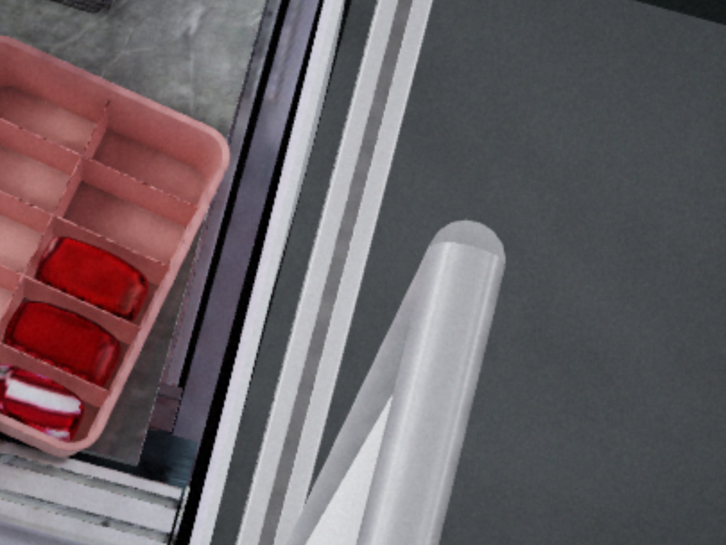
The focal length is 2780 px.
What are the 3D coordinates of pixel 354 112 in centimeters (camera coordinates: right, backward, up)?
(-0.5, -154.7, 8.9)

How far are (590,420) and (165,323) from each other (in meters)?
0.928

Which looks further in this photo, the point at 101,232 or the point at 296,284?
the point at 296,284

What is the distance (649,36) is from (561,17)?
0.109 metres

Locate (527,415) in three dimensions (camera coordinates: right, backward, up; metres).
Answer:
(0.190, -3.200, -0.164)

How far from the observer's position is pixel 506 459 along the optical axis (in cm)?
318.3

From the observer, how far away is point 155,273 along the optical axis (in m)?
2.371

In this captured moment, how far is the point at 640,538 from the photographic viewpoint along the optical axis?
10.417 ft

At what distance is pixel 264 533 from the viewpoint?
148.5 cm

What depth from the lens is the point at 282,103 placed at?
2502mm

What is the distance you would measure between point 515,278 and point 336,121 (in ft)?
0.924

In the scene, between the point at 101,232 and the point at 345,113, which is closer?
the point at 101,232

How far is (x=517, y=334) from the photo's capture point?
3225mm

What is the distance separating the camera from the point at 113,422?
2.367 m

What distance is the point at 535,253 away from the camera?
3255 mm

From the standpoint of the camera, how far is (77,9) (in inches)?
97.08

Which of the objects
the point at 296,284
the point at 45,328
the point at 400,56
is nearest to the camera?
the point at 400,56

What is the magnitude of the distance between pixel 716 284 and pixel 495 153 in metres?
0.302

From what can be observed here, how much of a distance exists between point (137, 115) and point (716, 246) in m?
1.092

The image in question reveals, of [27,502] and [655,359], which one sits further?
[655,359]

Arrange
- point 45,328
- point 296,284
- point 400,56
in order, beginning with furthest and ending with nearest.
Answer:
point 296,284 > point 45,328 > point 400,56

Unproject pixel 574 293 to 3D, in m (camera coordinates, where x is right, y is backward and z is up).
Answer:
(0.247, -3.247, -0.024)

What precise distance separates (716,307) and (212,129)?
1.067 meters
